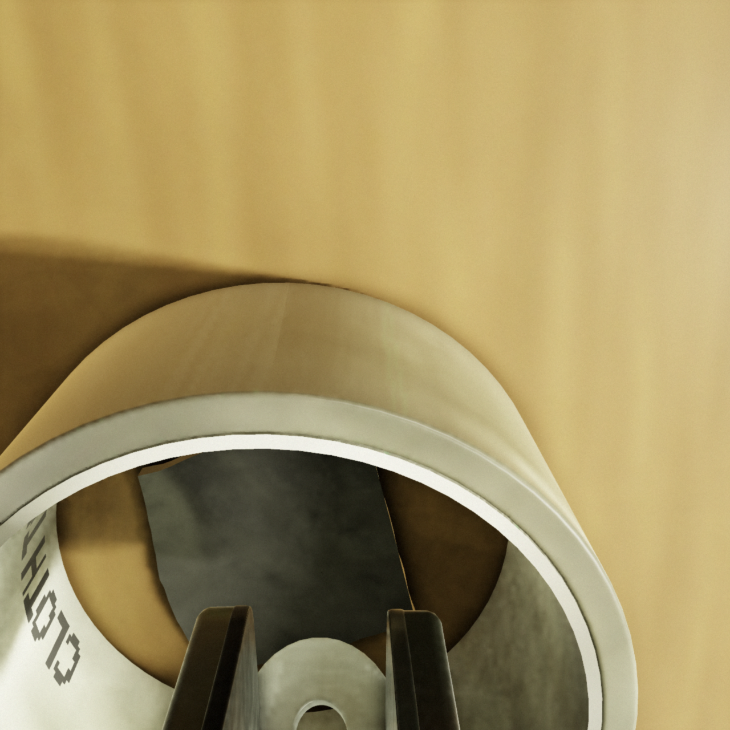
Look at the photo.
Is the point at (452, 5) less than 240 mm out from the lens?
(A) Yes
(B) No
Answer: (A) Yes
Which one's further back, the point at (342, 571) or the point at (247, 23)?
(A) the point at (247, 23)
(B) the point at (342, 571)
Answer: (B) the point at (342, 571)
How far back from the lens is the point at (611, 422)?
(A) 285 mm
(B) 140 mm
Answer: (B) 140 mm
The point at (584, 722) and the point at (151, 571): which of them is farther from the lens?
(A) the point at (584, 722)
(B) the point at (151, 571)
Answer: (B) the point at (151, 571)
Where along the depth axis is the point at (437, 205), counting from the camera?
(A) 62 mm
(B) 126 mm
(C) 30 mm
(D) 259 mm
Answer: (B) 126 mm
